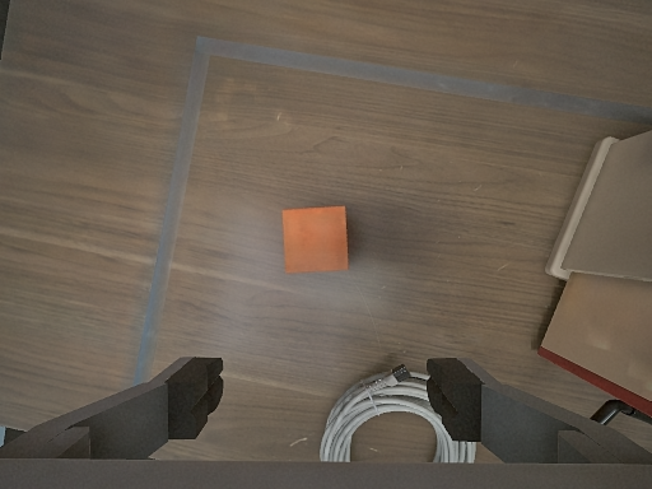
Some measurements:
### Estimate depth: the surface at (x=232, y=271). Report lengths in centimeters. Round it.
23 cm

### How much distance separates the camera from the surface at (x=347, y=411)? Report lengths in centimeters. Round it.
21 cm

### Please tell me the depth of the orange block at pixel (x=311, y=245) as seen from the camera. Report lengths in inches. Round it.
7 in

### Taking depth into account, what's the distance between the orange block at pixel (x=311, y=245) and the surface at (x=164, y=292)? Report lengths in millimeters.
183 mm

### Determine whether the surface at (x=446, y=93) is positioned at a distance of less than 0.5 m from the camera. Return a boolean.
True

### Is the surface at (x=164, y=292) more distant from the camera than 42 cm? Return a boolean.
False

